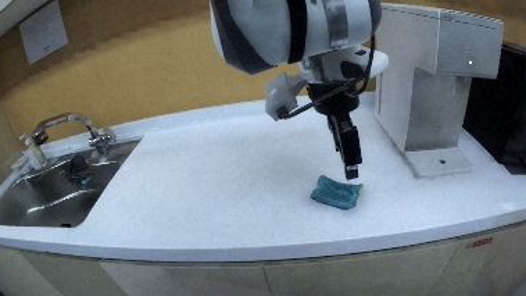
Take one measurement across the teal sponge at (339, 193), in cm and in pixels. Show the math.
Physical span ≈ 9.1 cm
Edges: (316, 189), (357, 197)
Span in pixels = √((357 − 316)² + (197 − 189)²) = 42 px
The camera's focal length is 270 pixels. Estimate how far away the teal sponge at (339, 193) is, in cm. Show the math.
Depth = focal length × physical span / span in pixels = 270 × 9.1 / 42 = 58.5 cm
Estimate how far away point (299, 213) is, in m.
0.549
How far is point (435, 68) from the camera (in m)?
0.418
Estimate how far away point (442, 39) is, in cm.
38.0
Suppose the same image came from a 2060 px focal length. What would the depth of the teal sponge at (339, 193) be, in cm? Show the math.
Depth = focal length × physical span / span in pixels = 2060 × 9.1 / 42 = 446.3 cm
